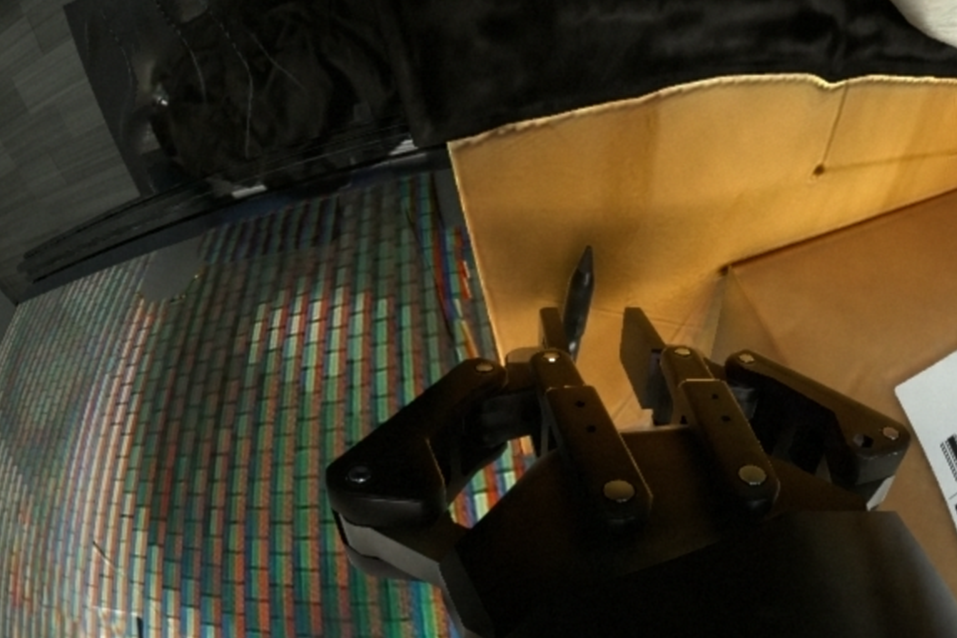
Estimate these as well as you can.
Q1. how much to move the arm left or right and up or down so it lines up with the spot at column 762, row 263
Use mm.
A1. right 81 / up 22

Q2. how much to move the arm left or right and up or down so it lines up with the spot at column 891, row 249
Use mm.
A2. right 149 / up 35

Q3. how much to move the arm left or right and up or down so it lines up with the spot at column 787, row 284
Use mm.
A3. right 89 / up 16

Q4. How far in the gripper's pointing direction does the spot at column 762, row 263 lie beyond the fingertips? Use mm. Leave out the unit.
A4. 21

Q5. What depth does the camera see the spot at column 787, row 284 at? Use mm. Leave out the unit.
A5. 173

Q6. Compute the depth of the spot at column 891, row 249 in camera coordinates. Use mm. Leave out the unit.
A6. 165

